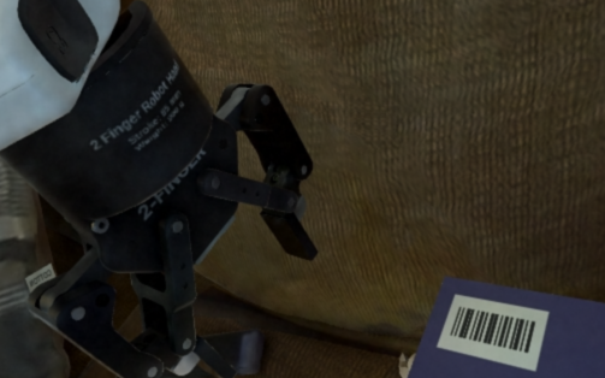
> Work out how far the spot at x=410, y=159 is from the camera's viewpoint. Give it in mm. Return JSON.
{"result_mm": 301}
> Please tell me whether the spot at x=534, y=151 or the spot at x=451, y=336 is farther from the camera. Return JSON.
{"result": "spot at x=534, y=151"}
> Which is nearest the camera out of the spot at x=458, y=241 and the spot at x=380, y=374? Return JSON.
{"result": "spot at x=458, y=241"}
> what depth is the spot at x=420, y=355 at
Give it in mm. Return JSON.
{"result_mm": 233}
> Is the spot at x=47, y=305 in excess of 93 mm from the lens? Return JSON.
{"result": true}
